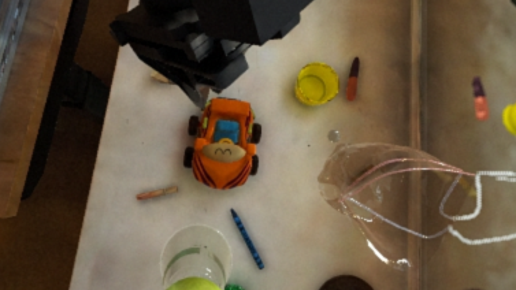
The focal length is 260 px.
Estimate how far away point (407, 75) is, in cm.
41.6
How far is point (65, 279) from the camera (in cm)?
110.6
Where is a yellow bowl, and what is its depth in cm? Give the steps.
Location: (310, 86)
Endpoints: (295, 83), (339, 83)
Span in the image = 339 − 295 = 44 px
Actual span ≈ 6.4 cm
Depth = focal length × actual span / span in the image = 260 × 6.4 / 44 = 37.8 cm
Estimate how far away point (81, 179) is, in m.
1.173
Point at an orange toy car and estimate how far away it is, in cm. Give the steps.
Location: (229, 163)
Endpoints: (218, 189), (226, 98)
Span in the image = √((226 − 218)² + (189 − 98)²) = 91 px
Actual span ≈ 11.2 cm
Depth = focal length × actual span / span in the image = 260 × 11.2 / 91 = 32.0 cm
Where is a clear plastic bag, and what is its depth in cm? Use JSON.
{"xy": [371, 197], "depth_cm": 37.9}
